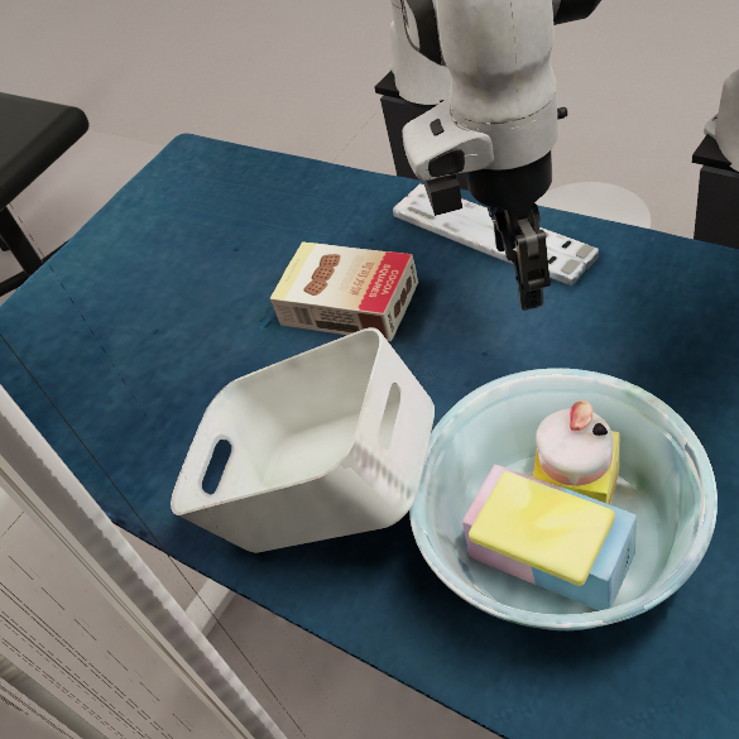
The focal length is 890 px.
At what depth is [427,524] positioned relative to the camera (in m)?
0.784

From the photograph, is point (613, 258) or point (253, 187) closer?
point (613, 258)

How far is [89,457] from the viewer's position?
1023mm

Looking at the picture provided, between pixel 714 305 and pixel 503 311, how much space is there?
228 mm

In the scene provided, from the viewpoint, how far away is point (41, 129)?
199.9 cm

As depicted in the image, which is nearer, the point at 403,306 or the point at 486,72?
the point at 486,72

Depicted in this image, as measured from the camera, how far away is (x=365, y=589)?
2.772 ft

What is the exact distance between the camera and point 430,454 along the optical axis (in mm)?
813

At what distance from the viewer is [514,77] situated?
0.694m

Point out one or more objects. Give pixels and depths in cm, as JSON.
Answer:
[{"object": "yellow block", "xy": [550, 534], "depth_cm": 75.2}, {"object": "white plastic bin", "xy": [294, 420], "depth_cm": 94.3}, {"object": "toy cake", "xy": [560, 435], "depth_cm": 79.3}, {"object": "snack box", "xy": [353, 282], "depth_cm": 105.1}]

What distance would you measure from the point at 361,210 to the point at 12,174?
1.070m

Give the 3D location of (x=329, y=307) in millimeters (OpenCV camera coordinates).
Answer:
(-47, -72, 1035)

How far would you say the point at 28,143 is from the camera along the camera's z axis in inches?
77.60

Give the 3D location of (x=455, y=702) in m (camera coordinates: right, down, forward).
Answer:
(0.073, 0.286, 0.760)

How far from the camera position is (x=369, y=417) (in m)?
0.738

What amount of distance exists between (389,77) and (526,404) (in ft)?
2.400

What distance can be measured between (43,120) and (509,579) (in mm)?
1672

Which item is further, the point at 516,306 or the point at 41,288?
the point at 41,288
